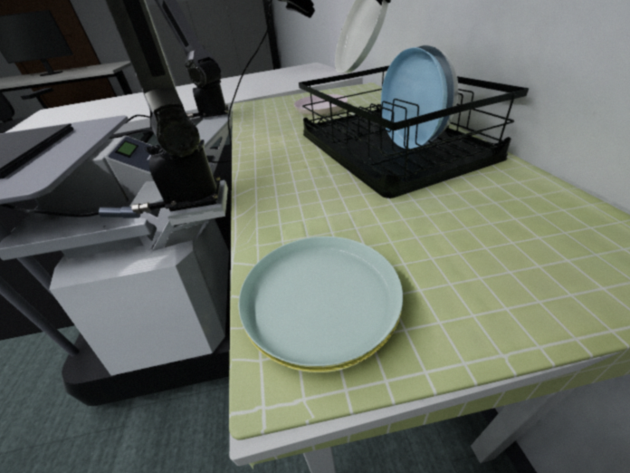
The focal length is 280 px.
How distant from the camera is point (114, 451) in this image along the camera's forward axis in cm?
88.7

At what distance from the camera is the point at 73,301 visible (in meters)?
0.736

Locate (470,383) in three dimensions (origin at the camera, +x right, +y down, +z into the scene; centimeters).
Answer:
(14.3, 13.5, 26.0)

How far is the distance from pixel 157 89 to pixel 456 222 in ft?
1.611

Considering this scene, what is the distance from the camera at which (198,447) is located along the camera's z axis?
0.877m

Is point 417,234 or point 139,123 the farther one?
point 139,123

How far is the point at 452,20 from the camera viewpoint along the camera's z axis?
2.292 ft

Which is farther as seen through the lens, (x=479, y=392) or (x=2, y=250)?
(x=2, y=250)

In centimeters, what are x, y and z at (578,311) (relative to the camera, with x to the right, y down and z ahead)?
(28.4, 8.1, 30.7)

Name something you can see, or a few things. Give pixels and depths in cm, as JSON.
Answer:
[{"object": "pale green plate", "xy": [299, 291], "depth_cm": 34.5}, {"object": "dark gray rectangular slab", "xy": [2, 149], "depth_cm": 69.0}, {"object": "black dish rack", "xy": [377, 120], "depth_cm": 47.2}, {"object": "white plate", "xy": [367, 25], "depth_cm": 62.8}]

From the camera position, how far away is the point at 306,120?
31.01 inches

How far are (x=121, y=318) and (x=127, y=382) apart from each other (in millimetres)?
275

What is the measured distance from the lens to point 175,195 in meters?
0.512

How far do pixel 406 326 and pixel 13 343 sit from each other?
1764 millimetres

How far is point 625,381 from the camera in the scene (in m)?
0.468

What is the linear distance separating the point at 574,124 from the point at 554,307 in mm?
345

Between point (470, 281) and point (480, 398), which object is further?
point (470, 281)

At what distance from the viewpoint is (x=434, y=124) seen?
56.5 centimetres
